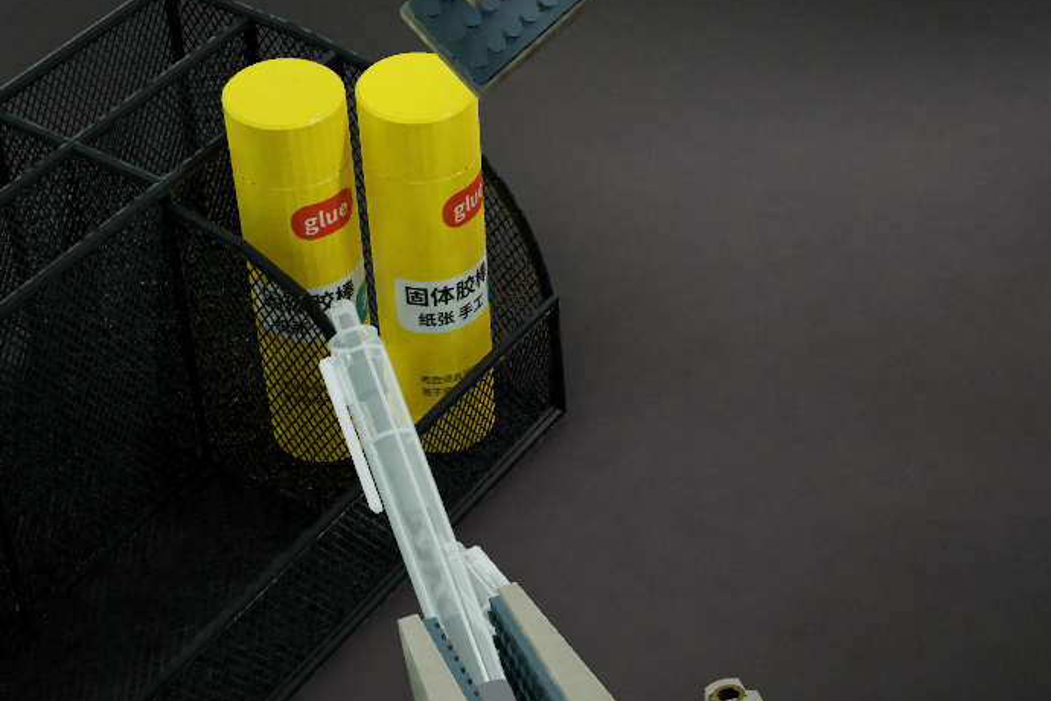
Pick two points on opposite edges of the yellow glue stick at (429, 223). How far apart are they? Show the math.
Real size: about 8.6 cm
Edges: (412, 53), (443, 362)
Size in the image = sqrt((443 - 412)^2 + (362 - 53)^2) = 311 px
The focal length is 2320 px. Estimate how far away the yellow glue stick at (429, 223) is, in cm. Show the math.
Depth = focal length * real size / size in the image = 2320 * 8.6 / 311 = 64.2 cm
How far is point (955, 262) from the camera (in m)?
0.74
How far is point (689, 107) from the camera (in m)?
0.80
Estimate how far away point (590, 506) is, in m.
0.66
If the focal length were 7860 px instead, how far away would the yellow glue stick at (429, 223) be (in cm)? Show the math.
Depth = focal length * real size / size in the image = 7860 * 8.6 / 311 = 217.4 cm
